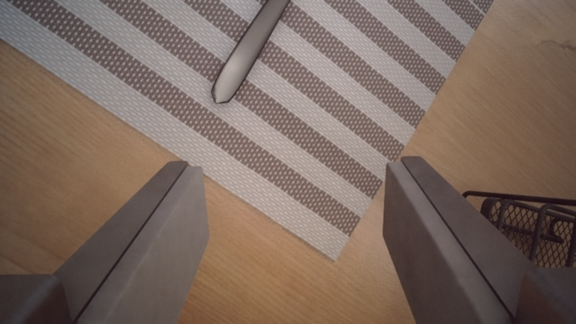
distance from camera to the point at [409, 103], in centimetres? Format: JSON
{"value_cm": 22.5}
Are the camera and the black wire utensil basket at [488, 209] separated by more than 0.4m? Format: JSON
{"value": false}
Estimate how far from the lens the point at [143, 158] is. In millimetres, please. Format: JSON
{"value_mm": 189}
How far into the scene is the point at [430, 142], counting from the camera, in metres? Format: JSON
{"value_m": 0.232}
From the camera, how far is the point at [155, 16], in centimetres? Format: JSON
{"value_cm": 18.8}
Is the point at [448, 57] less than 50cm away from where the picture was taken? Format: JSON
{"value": true}
